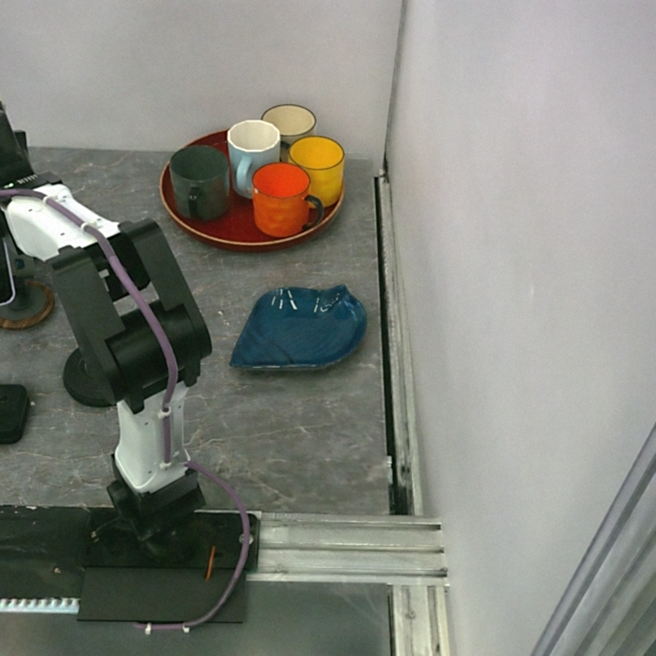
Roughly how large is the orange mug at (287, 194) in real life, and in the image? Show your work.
Real span ~ 11.5 cm
Edge pixels: (284, 162), (291, 235)
Apparent span = sqrt((291 - 284)**2 + (235 - 162)**2) = 73 px
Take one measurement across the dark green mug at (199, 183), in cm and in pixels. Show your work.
Real span ~ 8.9 cm
Edge pixels: (171, 183), (229, 183)
Apparent span = 229 - 171 = 58 px
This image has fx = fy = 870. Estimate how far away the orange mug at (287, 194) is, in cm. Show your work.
Distance = focal length * real span / apparent span = 870 * 11.5 / 73 = 137.1 cm
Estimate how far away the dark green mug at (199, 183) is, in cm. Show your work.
Distance = focal length * real span / apparent span = 870 * 8.9 / 58 = 133.5 cm
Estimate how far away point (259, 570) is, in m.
1.00
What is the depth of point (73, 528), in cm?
101.7
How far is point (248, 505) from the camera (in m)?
1.05
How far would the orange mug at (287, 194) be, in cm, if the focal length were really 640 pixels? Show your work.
Distance = focal length * real span / apparent span = 640 * 11.5 / 73 = 100.8 cm
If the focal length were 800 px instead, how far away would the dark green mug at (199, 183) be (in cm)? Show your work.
Distance = focal length * real span / apparent span = 800 * 8.9 / 58 = 122.8 cm
